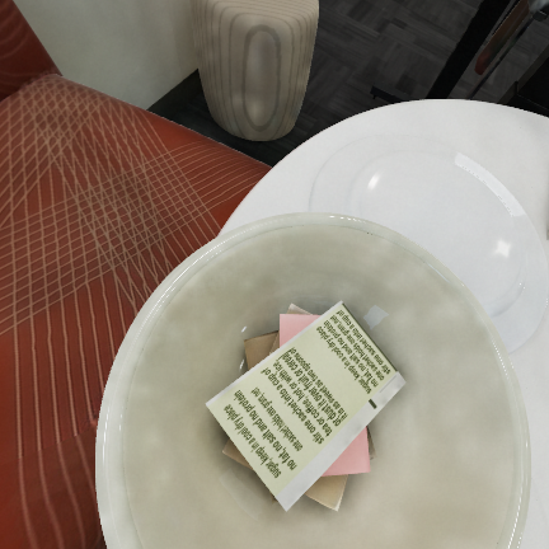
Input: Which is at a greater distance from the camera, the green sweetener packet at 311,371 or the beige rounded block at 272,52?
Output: the beige rounded block
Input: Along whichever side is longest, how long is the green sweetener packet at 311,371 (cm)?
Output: approx. 7 cm
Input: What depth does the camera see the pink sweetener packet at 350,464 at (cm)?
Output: approx. 10 cm
